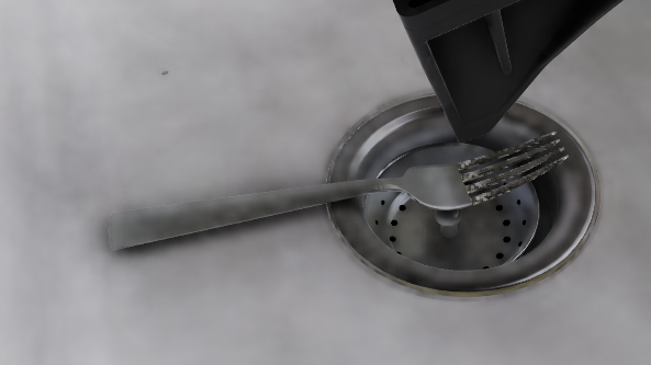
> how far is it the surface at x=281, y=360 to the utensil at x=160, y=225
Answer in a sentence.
As the crow flies, the surface at x=281, y=360 to the utensil at x=160, y=225 is 8.1 cm.
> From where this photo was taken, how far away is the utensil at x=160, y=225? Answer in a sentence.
Looking through the camera, the utensil at x=160, y=225 is about 32.1 cm away.
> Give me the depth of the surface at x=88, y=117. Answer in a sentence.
Along the camera's viewing axis, the surface at x=88, y=117 is 37.2 cm out.
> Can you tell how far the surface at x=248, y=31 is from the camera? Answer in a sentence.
The distance between the lens and the surface at x=248, y=31 is 40.8 cm.
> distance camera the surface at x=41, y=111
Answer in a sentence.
The surface at x=41, y=111 appears at a camera distance of 35.8 cm.
